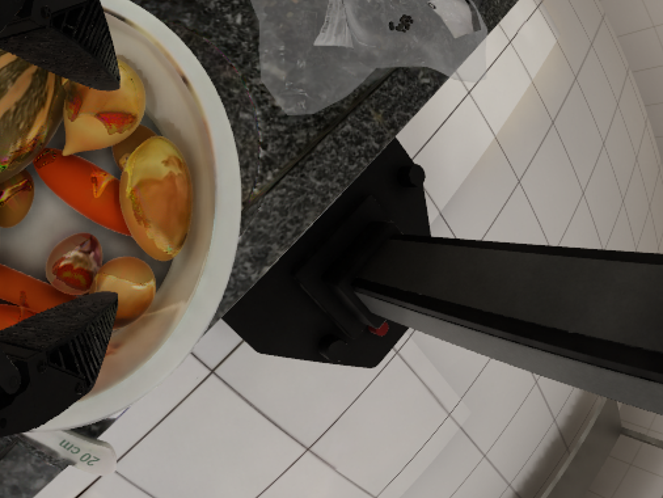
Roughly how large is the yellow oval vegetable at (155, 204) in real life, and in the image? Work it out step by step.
True size ≈ 7.5 cm
Endpoints: (155, 136), (155, 259)
Size in the image = 259 − 136 = 123 px
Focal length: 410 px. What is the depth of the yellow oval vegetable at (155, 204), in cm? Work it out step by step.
Depth = focal length × true size ÷ size in the image = 410 × 7.5 ÷ 123 = 25.0 cm
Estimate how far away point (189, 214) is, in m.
0.244
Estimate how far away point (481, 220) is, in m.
1.420
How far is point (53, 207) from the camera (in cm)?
26.2
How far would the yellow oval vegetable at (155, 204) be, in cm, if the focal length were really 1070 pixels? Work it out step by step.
Depth = focal length × true size ÷ size in the image = 1070 × 7.5 ÷ 123 = 65.2 cm
